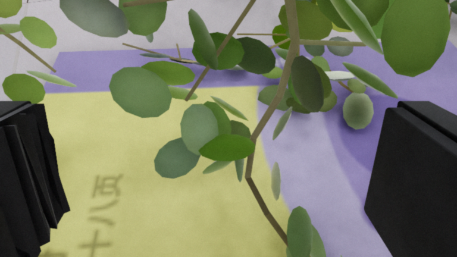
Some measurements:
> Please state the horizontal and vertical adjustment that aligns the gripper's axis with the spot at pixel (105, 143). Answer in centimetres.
5.5 left and 3.0 down
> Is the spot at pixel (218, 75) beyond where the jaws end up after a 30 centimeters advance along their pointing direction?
nope
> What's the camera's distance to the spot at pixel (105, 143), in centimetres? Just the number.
14.4
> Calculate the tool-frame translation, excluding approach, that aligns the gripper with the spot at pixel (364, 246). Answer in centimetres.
5.4 right and 5.3 down
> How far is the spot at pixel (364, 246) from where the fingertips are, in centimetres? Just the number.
8.0
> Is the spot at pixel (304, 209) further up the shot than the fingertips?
nope
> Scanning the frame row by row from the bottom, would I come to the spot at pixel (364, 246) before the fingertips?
yep
